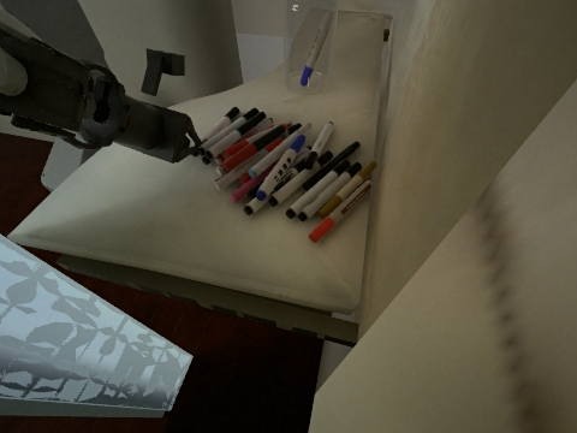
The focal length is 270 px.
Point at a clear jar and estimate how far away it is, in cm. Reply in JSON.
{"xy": [301, 27], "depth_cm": 47.6}
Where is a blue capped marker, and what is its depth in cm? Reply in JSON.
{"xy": [286, 161], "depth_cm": 41.3}
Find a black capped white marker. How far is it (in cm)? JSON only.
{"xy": [227, 130], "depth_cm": 46.7}
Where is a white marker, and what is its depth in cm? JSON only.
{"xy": [273, 156], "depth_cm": 42.7}
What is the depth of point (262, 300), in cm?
37.0
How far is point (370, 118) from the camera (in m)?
0.526
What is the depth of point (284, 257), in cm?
35.1
